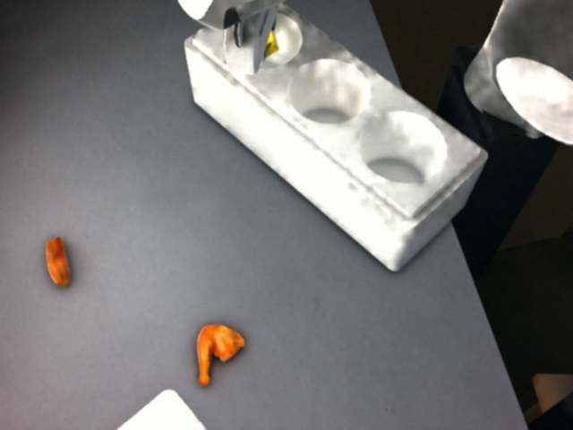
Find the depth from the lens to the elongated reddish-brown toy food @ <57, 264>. Roughly 85.0 centimeters
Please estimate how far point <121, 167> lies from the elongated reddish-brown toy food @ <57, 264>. Roughly 16.9 centimeters
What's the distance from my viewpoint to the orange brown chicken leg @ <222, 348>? Roughly 79.9 centimeters
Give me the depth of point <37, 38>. Roughly 106.4 centimeters
